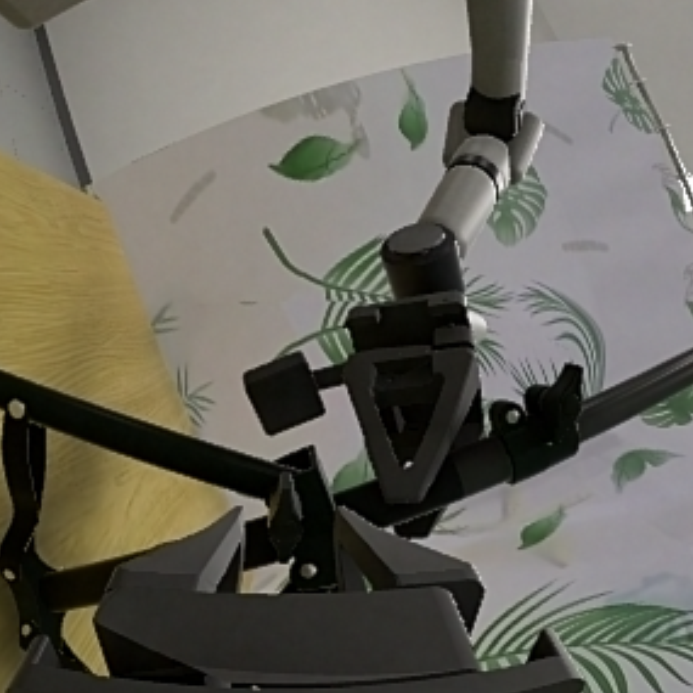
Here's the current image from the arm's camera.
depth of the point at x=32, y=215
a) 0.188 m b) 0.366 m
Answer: b
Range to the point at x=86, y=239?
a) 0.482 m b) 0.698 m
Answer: a
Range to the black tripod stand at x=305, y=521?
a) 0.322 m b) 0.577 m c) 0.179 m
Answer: c
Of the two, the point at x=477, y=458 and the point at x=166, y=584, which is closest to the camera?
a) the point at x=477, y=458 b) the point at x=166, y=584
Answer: b
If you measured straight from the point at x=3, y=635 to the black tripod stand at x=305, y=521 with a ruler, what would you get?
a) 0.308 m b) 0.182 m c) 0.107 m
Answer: b
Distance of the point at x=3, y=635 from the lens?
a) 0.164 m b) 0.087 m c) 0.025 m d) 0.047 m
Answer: a
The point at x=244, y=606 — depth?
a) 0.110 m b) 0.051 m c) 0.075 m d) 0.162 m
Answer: c
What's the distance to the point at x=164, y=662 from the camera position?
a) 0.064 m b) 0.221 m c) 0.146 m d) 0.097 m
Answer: a
